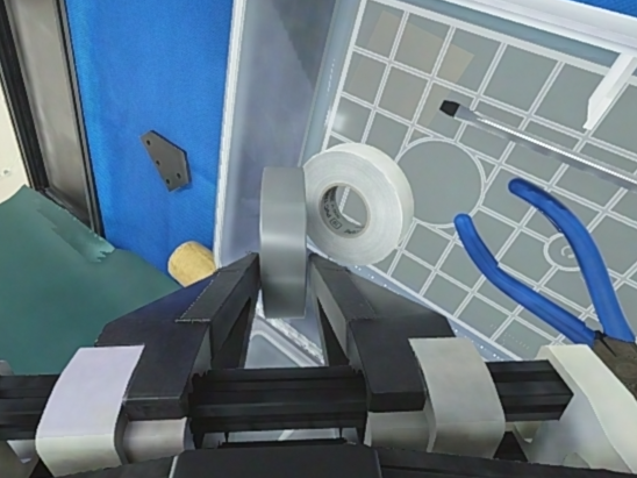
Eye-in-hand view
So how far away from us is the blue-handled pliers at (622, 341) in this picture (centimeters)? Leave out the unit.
17.2
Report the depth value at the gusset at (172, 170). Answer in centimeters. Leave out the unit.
33.2
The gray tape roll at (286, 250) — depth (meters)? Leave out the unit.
0.148
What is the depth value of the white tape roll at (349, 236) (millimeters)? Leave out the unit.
225
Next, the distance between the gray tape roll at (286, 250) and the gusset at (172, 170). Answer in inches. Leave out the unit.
9.1
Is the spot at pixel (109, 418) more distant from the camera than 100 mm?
No.
